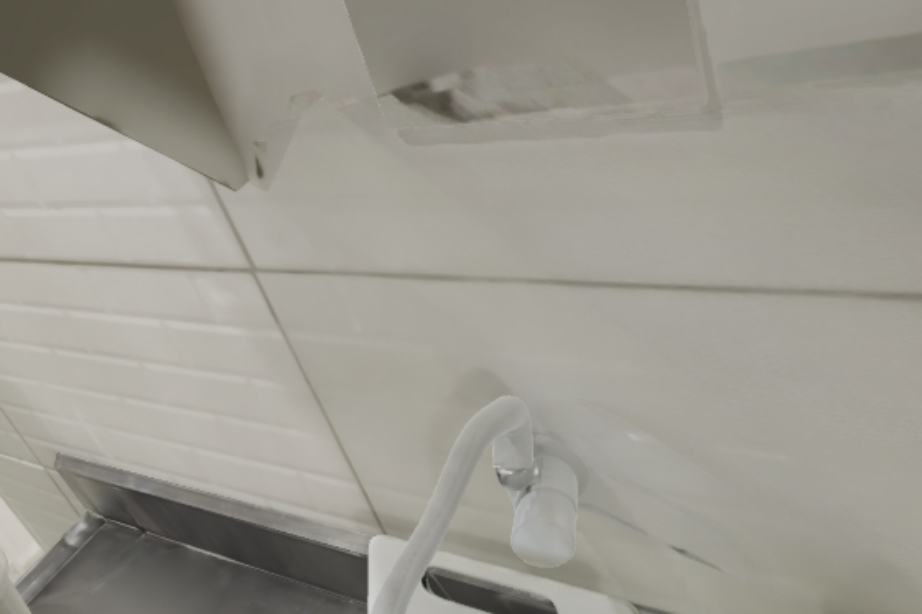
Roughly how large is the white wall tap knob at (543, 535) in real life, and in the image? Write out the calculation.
Real span: about 4.9 cm
Opposite edges: (543, 489), (543, 567)
Apparent span = 567 - 489 = 78 px
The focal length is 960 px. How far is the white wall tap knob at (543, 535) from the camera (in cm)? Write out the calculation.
Distance = focal length * real span / apparent span = 960 * 4.9 / 78 = 60.3 cm
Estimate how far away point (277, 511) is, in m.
0.971
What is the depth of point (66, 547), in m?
1.216
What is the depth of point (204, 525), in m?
1.066
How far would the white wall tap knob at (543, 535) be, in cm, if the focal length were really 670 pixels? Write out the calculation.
Distance = focal length * real span / apparent span = 670 * 4.9 / 78 = 42.1 cm
